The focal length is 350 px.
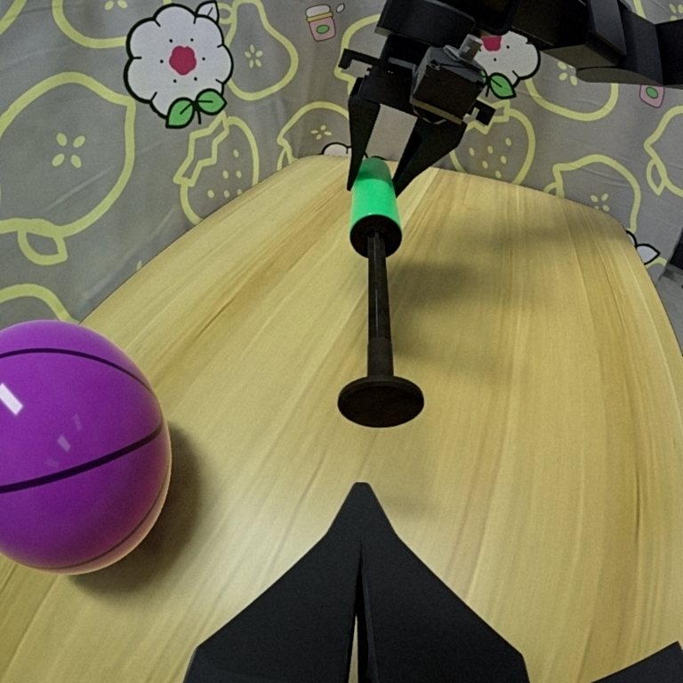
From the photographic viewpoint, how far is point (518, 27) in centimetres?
18.9

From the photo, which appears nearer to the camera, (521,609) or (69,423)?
(69,423)

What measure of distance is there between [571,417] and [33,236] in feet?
1.630

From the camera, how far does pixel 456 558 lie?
15.7 centimetres

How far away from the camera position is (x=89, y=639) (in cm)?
11.2

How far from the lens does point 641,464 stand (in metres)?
0.177

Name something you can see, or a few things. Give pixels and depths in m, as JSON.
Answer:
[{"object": "green hand pump", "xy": [364, 402], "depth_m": 0.111}]

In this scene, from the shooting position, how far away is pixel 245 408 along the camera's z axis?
231 millimetres

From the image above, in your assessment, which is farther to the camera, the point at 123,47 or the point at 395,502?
the point at 123,47

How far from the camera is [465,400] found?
0.229 meters

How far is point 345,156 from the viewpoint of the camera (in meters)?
0.623

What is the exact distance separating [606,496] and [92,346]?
0.301m

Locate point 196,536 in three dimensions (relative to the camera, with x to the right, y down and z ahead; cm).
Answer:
(-8.3, 11.2, 16.8)

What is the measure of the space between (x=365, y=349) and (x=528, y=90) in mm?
508

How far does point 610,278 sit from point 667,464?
0.242 m

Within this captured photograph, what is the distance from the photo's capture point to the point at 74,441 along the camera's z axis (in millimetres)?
98

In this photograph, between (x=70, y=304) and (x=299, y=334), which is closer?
(x=299, y=334)

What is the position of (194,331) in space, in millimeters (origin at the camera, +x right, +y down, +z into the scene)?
(-128, -9, 287)
